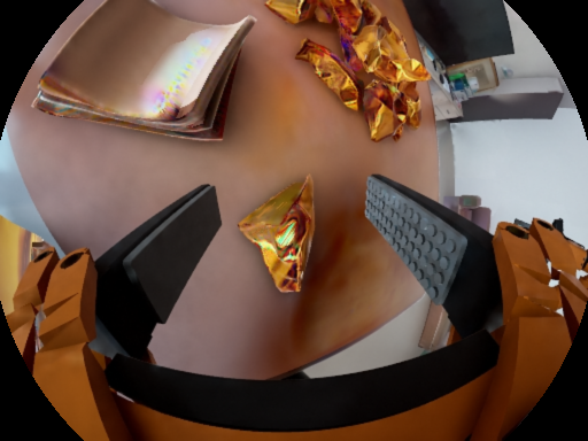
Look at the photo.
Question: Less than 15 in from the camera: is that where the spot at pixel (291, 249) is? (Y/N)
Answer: Y

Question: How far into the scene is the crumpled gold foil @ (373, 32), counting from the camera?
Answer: about 6.8 in

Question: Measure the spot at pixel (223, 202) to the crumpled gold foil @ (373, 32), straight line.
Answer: about 10.5 in

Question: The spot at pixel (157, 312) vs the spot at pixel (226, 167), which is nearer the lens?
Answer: the spot at pixel (157, 312)

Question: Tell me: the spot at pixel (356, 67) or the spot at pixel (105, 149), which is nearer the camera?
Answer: the spot at pixel (105, 149)

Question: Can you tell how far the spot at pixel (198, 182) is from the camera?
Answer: about 5.8 in

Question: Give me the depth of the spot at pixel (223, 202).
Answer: about 6.3 in

